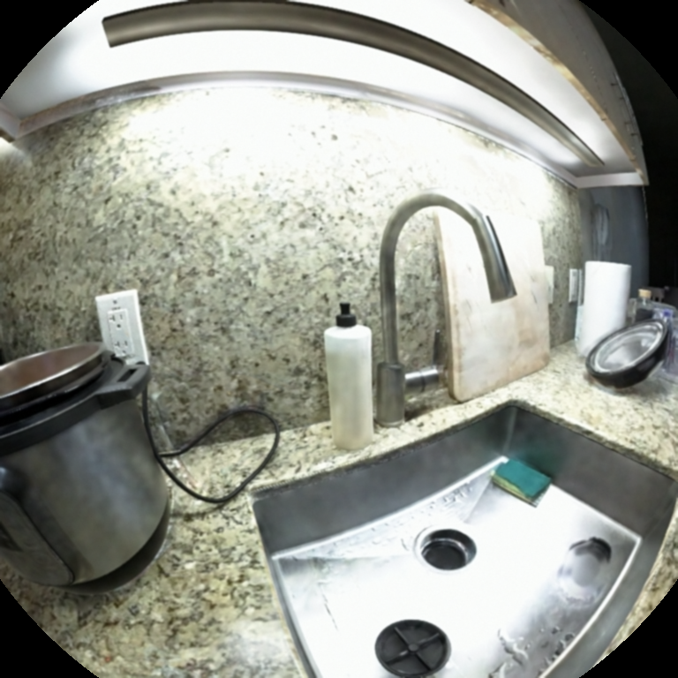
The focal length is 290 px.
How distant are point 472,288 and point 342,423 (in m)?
0.347

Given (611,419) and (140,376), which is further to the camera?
(611,419)

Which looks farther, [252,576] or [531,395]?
[531,395]

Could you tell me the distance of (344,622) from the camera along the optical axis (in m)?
0.239

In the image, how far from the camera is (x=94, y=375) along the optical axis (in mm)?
171

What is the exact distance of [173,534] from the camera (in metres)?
0.231

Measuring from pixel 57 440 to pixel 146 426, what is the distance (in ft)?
0.456

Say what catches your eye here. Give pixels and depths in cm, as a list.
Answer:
- black power cord (144,411): 25.9 cm
- white soap bottle (346,348): 35.8 cm
- sink stopper (419,637): 19.8 cm
- pot lid (610,368): 44.8 cm

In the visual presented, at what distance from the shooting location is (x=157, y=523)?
0.201m

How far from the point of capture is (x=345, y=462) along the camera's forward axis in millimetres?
375

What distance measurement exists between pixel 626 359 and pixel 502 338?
337 millimetres

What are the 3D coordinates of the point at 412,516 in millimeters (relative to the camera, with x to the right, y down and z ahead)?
(130, 313, 425)

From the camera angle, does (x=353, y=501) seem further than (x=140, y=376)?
Yes

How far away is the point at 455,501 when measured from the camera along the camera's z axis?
0.444 m

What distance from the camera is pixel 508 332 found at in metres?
0.542

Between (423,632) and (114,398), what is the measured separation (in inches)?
16.40

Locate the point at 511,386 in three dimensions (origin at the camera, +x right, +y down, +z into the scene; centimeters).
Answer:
(38.3, 10.5, 55.0)

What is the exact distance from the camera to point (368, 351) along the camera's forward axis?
0.375 meters
